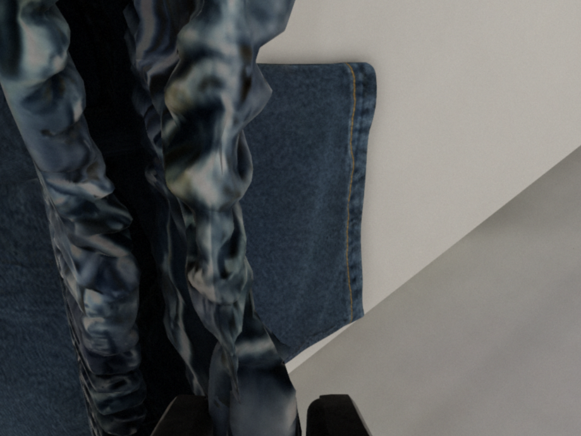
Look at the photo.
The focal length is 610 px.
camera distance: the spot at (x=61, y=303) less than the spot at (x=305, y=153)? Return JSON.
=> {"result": true}
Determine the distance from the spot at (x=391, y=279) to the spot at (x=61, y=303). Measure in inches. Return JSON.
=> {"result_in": 11.9}
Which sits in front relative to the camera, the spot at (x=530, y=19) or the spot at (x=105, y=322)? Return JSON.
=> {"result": "spot at (x=105, y=322)"}
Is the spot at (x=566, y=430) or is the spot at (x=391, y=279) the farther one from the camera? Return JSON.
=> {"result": "spot at (x=391, y=279)"}
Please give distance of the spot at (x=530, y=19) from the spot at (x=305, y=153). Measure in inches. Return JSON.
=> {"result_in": 7.2}
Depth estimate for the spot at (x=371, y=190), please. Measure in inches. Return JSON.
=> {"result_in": 16.0}
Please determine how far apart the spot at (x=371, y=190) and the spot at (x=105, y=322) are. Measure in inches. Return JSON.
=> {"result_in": 12.8}
